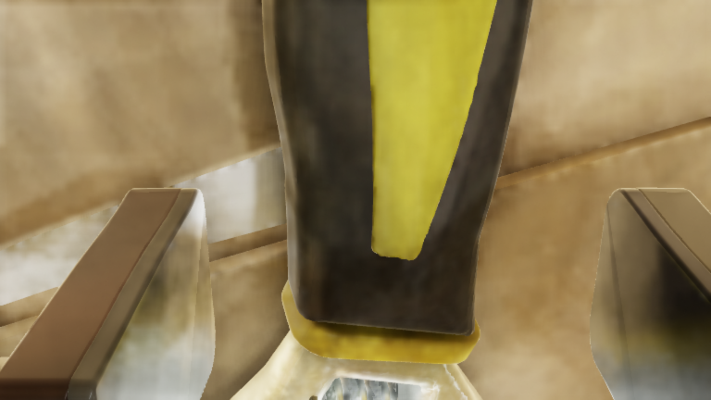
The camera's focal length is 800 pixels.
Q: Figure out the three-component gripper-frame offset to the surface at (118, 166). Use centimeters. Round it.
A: left 3 / up 1 / forward 1
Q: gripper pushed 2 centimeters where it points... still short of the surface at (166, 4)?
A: Nope.
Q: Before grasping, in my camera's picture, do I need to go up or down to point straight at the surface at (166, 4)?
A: up
